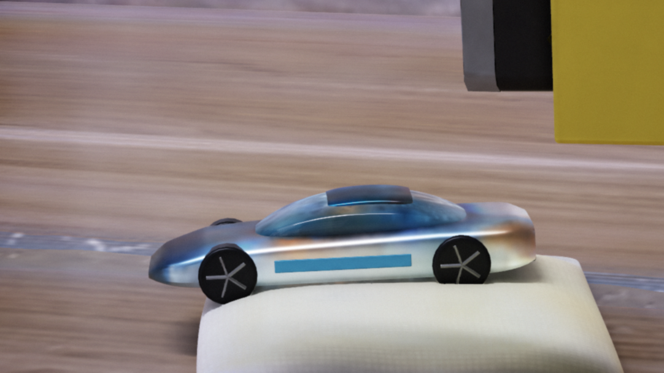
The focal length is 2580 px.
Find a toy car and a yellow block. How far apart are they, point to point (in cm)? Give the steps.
Toy car: pixel (364, 230), depth ≈ 50.6 cm
Yellow block: pixel (618, 54), depth ≈ 37.2 cm
Offset in the image plane ≈ 5.0 cm
Depth offset = 50.6 - 37.2 = 13.4 cm
Distance = √(offset in the image plane² + depth offset²) = √(5.0² + 13.4²) = 14.3 cm
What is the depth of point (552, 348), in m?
0.46
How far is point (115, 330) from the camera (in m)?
0.53
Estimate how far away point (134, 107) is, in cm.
72.8
